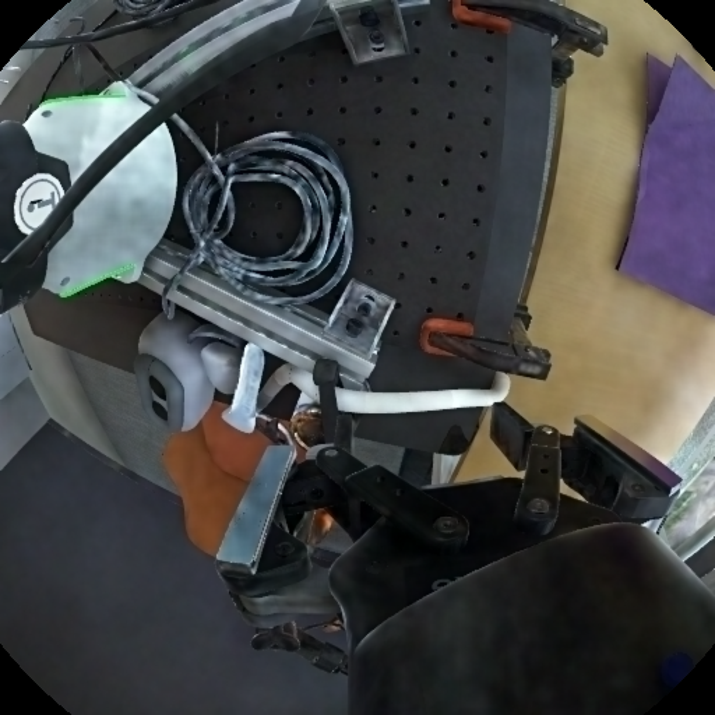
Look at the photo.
What's the depth of the metal bracket @ (359, 309) in this frame? Give it in cm.
=> 24.3 cm.
Tell me the distance between the camera and the headset @ (179, 359). Give it in cm.
=> 27.4 cm.
In this picture, how far from the camera is the grey cable coil @ (217, 260)? Give it in cm.
=> 23.2 cm.
Depth estimate for pixel (507, 506), please. Give it in cm.
=> 7.7 cm.
